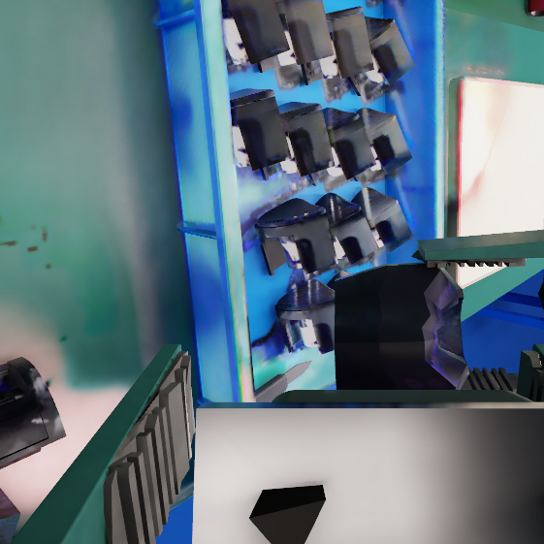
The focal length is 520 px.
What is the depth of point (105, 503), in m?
0.085
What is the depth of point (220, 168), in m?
0.357
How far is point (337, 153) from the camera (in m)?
0.486
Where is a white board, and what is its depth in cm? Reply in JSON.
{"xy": [514, 175], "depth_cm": 85.9}
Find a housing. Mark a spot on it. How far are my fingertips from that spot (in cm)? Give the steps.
Where the fingertips would meet: pixel (356, 389), depth: about 13.1 cm
Housing: pixel (308, 309), depth: about 48.3 cm
Ahead = object depth - fingertip depth = 48.3 - 13.1 = 35.2 cm
Right of the fingertips: about -2.9 cm
Down from the fingertips: about 2.2 cm
Straight-line distance = sqrt(ahead^2 + right^2 + down^2) = sqrt(35.2^2 + (-2.9)^2 + 2.2^2) = 35.4 cm
